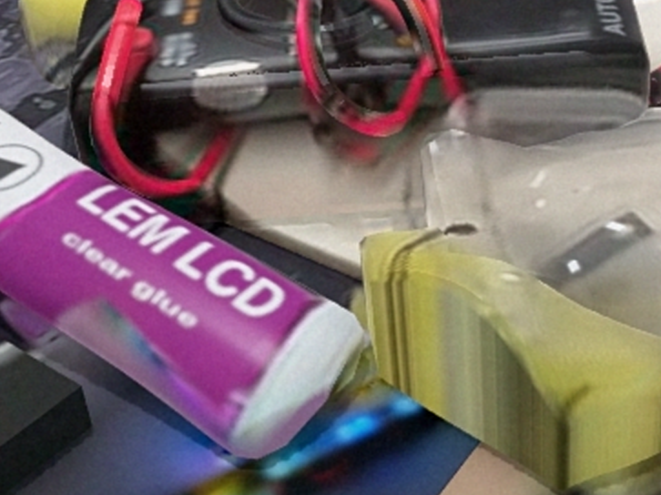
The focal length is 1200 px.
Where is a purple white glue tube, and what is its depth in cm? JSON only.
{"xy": [97, 264], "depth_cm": 21.3}
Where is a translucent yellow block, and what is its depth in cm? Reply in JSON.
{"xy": [541, 352], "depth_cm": 18.5}
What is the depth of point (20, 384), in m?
0.204
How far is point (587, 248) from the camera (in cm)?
21.6
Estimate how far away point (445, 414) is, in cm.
20.4
